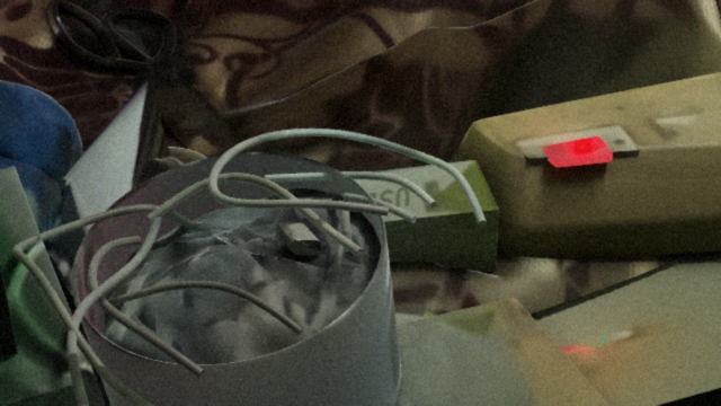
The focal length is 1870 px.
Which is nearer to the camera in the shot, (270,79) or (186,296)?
(186,296)

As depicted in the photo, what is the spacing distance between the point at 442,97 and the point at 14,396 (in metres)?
0.367

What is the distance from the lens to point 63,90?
1.057 metres

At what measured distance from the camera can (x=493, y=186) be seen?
36.90 inches

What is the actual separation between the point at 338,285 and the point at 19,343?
14.4cm

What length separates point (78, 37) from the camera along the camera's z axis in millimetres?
1087

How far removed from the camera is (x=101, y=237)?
849 millimetres

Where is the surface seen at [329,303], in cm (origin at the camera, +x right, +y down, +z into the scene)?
(-1.3, 4.3, 80.5)

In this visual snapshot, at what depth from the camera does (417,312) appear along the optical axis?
0.906 meters

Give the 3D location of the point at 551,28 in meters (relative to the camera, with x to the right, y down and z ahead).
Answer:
(0.105, -0.095, 1.025)

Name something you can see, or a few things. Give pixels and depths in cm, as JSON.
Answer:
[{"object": "white tub", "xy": [165, 274], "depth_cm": 83.1}]

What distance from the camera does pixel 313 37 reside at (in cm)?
109.2

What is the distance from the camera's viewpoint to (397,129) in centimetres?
100.6

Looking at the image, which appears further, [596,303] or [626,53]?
[626,53]

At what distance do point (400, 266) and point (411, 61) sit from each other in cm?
14.2

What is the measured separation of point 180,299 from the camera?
812 mm

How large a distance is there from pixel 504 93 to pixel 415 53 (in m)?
0.054

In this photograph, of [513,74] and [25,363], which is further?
[513,74]
